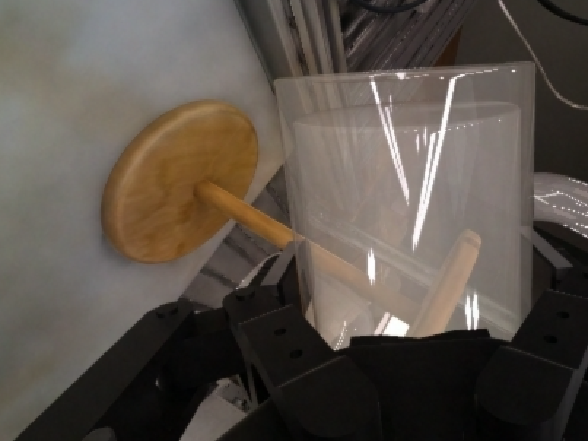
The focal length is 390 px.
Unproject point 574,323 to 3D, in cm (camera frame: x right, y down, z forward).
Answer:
(5.4, 2.0, 6.7)

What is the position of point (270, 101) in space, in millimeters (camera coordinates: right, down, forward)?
(-17, -126, 421)

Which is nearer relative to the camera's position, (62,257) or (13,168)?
(13,168)

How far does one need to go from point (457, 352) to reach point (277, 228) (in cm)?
27.2

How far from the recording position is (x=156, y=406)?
9.8cm

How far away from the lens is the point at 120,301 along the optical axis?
0.408m

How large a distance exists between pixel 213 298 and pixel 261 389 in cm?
47.1

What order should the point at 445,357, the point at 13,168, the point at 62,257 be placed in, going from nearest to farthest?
the point at 445,357 → the point at 13,168 → the point at 62,257

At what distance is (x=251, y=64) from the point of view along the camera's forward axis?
36.9cm

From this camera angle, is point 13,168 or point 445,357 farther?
point 13,168

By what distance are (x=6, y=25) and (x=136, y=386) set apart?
21.1 cm

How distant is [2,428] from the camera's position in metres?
0.381

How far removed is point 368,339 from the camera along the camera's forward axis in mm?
89

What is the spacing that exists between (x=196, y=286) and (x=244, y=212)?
0.180m

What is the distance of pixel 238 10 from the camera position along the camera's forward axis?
1.079 ft

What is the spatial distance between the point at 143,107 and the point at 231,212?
104mm

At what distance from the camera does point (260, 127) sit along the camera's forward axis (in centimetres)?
43.2

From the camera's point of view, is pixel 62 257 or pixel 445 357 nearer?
pixel 445 357

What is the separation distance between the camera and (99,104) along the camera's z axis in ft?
0.932

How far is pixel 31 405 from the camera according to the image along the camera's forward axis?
1.287 feet

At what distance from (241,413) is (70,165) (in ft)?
1.515

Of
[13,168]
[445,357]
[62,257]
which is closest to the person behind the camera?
[445,357]

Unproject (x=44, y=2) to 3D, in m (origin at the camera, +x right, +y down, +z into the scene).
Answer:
(-0.119, -0.112, 0.230)
